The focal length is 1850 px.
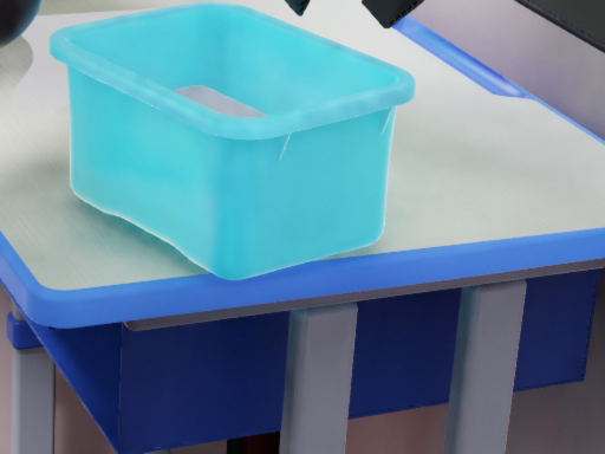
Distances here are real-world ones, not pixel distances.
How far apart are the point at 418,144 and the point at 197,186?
0.280 meters

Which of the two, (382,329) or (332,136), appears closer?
(332,136)

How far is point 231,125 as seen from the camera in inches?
38.62

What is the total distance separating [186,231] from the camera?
3.434 feet

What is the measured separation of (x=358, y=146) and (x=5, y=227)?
216 mm

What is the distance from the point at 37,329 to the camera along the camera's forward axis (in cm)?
130.9

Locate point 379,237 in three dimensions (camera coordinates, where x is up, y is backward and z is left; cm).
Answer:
(-0.6, -109.7, -4.6)

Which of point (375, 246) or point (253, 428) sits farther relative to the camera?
point (253, 428)

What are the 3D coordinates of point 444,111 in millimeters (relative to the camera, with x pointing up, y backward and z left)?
(83, -1335, -103)

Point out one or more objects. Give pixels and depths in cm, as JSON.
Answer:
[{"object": "light blue plastic basin", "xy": [285, 163], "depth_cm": 101.7}]

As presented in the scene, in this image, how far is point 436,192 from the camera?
3.906ft

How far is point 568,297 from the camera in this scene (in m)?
1.263

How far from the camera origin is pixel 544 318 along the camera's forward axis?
1261 millimetres

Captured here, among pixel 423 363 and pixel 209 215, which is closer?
pixel 209 215

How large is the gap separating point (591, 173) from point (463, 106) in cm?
14.0

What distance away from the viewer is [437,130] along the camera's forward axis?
129.7cm

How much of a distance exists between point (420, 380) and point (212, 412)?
150 mm

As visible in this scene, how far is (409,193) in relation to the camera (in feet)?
3.890
